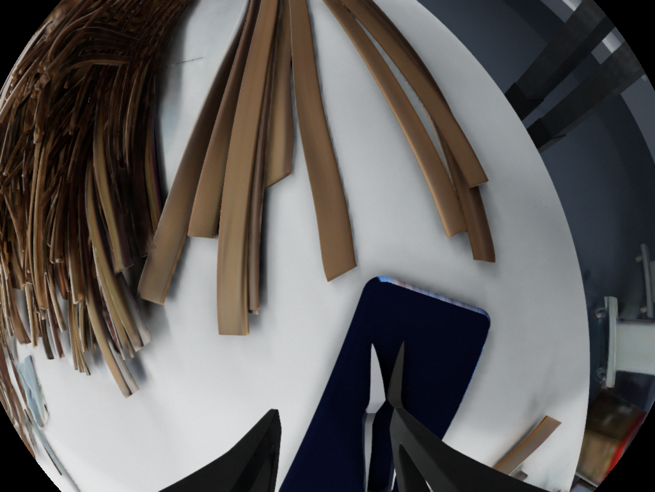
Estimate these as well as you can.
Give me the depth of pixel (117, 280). 4.3 inches.
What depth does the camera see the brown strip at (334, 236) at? 5.2 inches.
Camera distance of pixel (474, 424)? 4.6 inches.
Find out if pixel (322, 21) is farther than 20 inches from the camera No.
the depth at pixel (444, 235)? 5.4 inches.
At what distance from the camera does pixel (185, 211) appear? 5.2 inches.
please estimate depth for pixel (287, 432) 4.6 inches.
